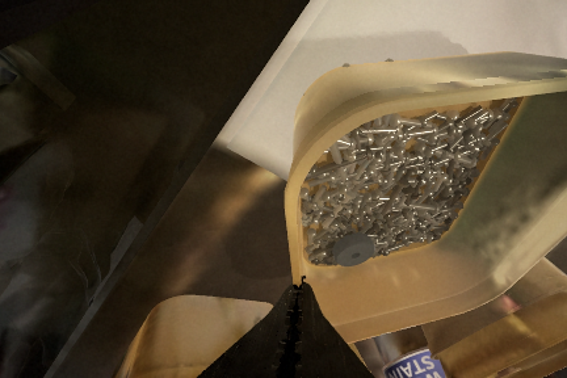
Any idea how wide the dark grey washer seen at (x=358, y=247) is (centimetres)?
Close to 3.0 cm.

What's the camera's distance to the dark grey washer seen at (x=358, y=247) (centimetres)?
About 18.9 cm from the camera.

